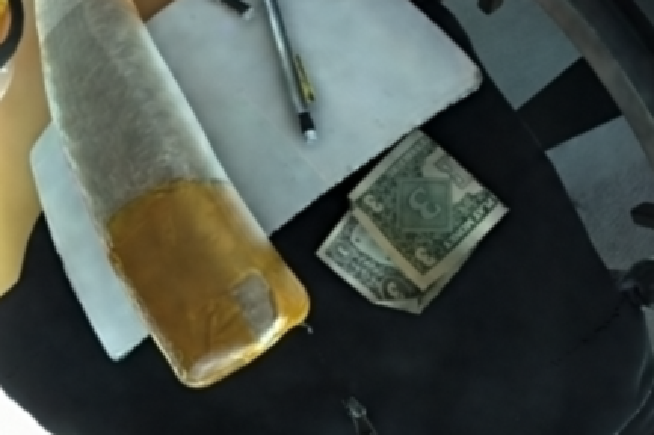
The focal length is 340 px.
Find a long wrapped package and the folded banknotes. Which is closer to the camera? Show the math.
Long wrapped package: at (160, 263), depth ≈ 12.0 cm
Folded banknotes: at (404, 230), depth ≈ 17.5 cm
Compare the depths: 12.0 < 17.5
Closer: long wrapped package
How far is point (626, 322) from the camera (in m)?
0.17
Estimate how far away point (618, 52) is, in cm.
11.8
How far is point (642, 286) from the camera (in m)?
0.17
